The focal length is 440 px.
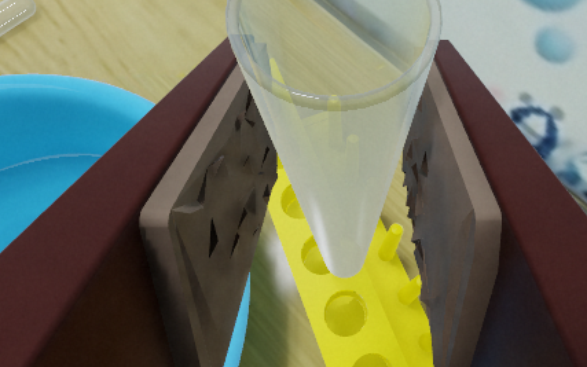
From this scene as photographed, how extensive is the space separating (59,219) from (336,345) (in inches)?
8.04

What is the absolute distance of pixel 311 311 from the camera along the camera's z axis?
0.225 m

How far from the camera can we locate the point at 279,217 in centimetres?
24.4

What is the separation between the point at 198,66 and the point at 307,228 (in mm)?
191

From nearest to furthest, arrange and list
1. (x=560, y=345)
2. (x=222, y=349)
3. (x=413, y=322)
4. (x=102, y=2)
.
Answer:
(x=560, y=345) → (x=222, y=349) → (x=413, y=322) → (x=102, y=2)

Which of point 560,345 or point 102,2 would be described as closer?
point 560,345

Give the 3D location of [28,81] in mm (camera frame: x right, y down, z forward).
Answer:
(-150, -61, 285)

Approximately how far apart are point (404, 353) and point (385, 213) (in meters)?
0.095

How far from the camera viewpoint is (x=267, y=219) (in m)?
0.332

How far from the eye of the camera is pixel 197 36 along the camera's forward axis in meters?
0.397

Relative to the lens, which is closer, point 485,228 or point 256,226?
point 485,228

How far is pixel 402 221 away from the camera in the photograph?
12.57 inches

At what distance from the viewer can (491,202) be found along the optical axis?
31 millimetres

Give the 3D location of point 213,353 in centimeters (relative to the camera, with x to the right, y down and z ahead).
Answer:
(-0.7, 1.5, 4.4)

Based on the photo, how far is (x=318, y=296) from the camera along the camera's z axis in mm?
227

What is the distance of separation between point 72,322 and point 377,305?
21.0 cm

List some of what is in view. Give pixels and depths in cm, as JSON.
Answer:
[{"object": "clear test tube", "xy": [293, 21], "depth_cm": 5.1}]

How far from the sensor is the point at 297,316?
306mm
